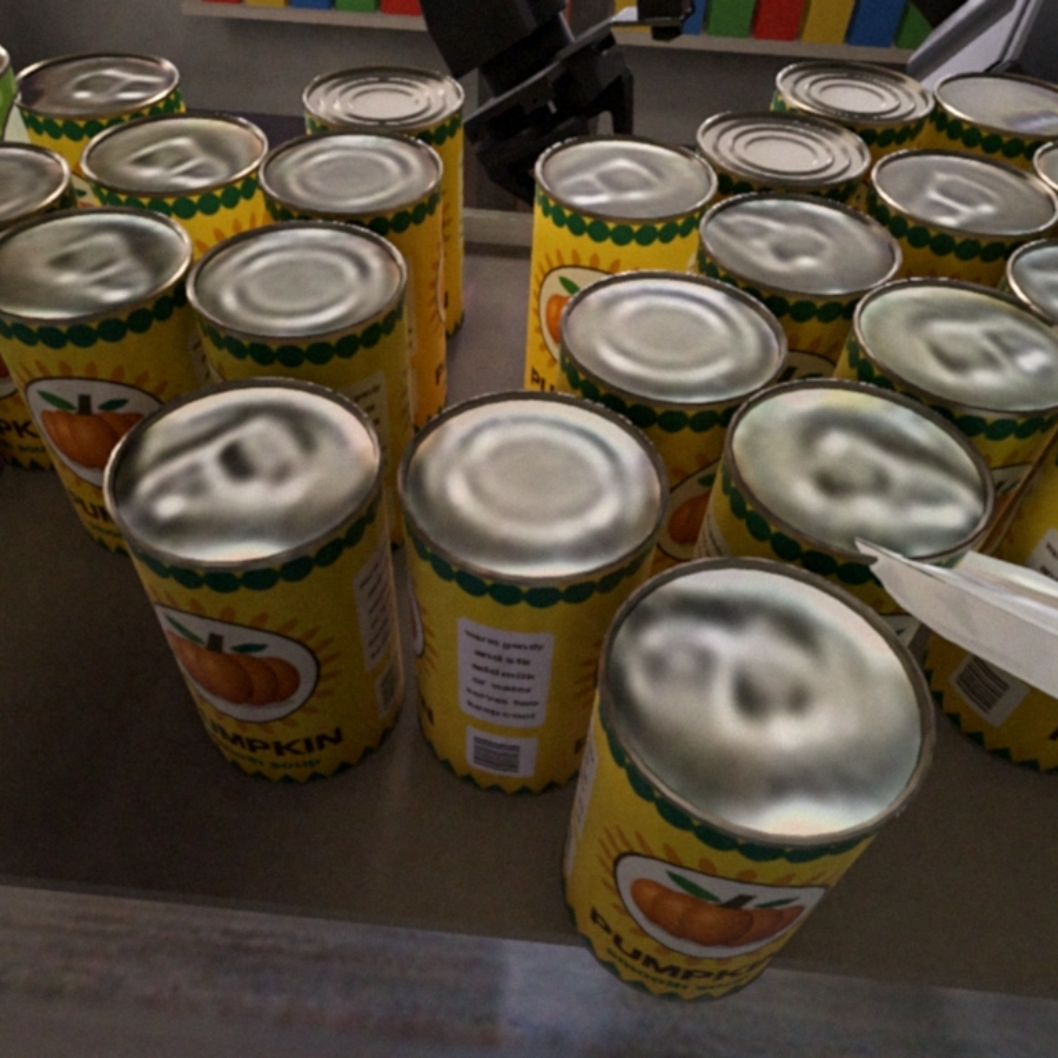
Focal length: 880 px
Not the length, the width: how wide is the yellow can near (732, 776)? I need it in cm. Roughly is fine. Just the number. 5
How far into the scene is the yellow can near (732, 776), counting from the camera? I need it in cm. Roughly is fine. Just the number. 14
